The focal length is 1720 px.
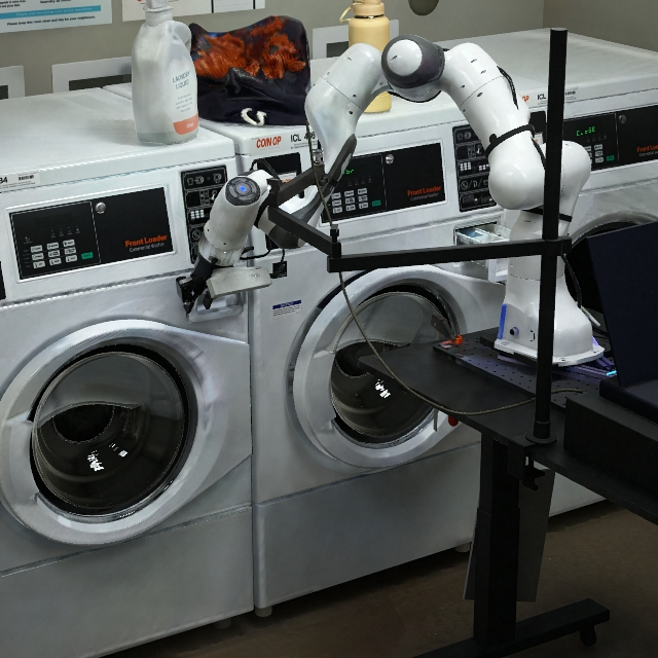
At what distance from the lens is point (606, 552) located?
4269mm

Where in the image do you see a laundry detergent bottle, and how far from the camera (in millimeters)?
(158, 41), 3428 millimeters

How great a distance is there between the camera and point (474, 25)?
15.718 feet

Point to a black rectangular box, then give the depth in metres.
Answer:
(616, 433), 2.836 metres

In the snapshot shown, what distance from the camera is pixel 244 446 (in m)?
3.678

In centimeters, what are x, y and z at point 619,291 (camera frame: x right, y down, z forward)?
(49.3, -6.4, 291.1)

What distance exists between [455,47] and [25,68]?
1.257m

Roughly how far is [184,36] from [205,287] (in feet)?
1.701

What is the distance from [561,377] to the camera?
3.261 metres

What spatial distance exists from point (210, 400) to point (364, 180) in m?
0.587

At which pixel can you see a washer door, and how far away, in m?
[126,423], 3.668 m

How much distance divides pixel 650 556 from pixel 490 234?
0.961 metres

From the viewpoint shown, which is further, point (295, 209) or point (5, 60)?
point (5, 60)

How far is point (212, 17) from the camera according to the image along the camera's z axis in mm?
4329

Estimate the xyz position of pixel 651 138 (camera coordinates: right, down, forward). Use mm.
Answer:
(785, -464, 4177)

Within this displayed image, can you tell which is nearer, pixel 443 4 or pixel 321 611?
pixel 321 611

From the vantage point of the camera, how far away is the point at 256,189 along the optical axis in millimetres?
3284

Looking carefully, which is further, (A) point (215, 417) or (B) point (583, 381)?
(A) point (215, 417)

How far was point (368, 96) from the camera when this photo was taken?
333.8 centimetres

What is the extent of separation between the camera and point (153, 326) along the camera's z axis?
3466 millimetres
